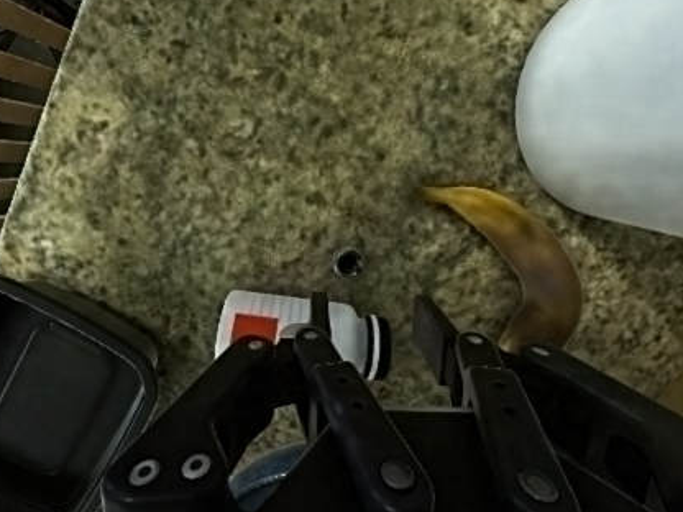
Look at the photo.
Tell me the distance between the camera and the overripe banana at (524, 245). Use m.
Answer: approximately 0.222 metres
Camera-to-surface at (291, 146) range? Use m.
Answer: approximately 0.217 metres
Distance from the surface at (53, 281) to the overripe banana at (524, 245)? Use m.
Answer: approximately 0.321 metres
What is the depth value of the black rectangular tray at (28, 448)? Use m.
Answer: approximately 0.265 metres
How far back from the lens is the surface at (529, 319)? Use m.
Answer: approximately 0.248 metres
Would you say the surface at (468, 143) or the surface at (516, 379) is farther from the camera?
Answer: the surface at (468, 143)
